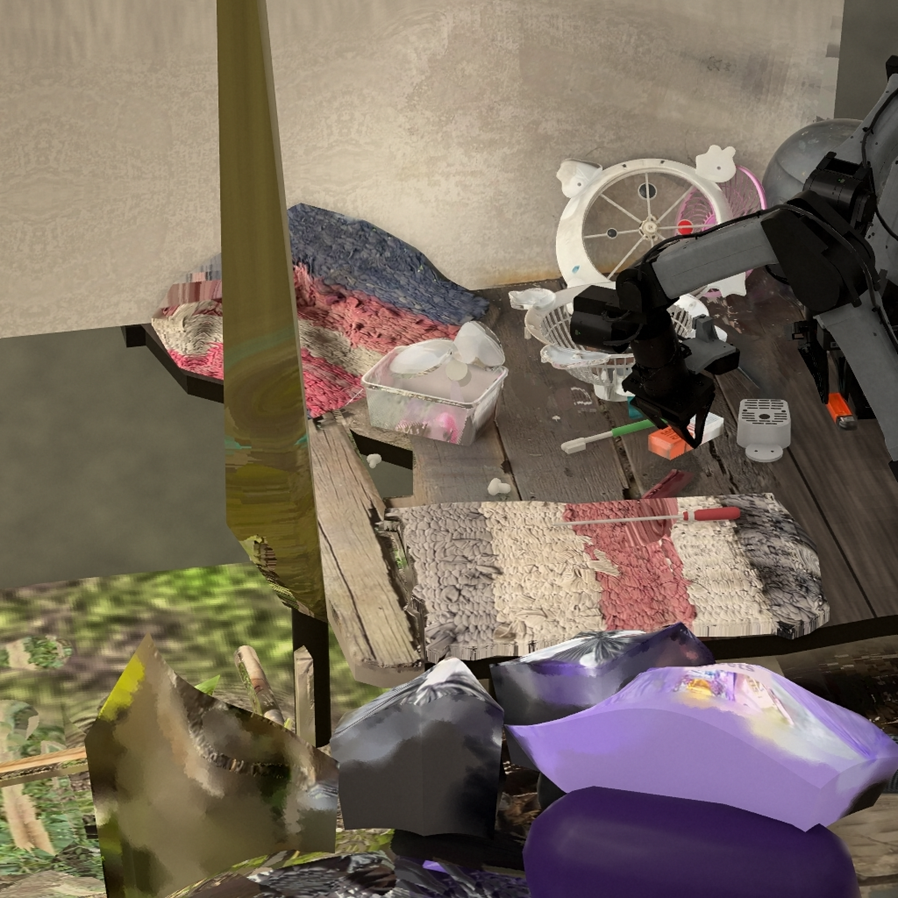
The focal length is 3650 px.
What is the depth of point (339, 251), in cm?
486.8
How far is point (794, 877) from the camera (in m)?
3.698
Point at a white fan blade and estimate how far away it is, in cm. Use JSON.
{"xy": [484, 348], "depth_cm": 458.2}
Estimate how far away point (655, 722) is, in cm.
377.5
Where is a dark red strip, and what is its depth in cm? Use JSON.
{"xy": [680, 478], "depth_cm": 444.6}
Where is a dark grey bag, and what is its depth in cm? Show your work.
Location: (438, 718)
Endpoints: (330, 739), (500, 749)
Span in the image = sqrt((500 - 330)^2 + (749 - 739)^2) = 170 px
Real span ≈ 18.3 cm
Distance = focal length * real span / span in the image = 3650 * 18.3 / 170 = 392.9 cm
